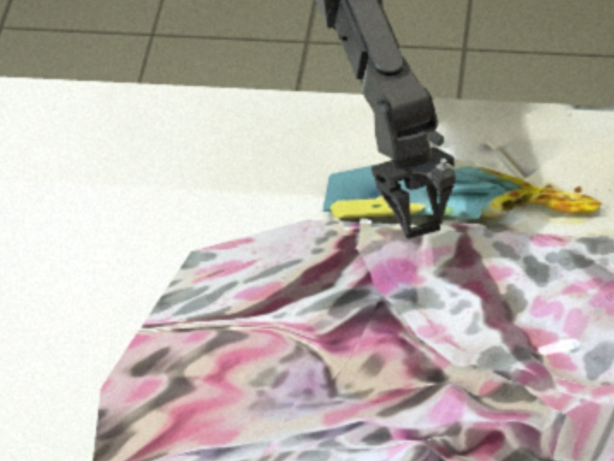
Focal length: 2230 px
Ranking the surface at column 227, row 270 and the surface at column 257, row 85 by depth, the farther comes out as the surface at column 257, row 85.
By my estimate, the surface at column 583, row 399 is 2.9 m from the camera.
The surface at column 466, row 346 has a depth from the camera of 3.1 m.
The distance from the camera to the surface at column 521, row 384 is 3.0 m.
The depth of the surface at column 501, row 238 is 3.2 m.
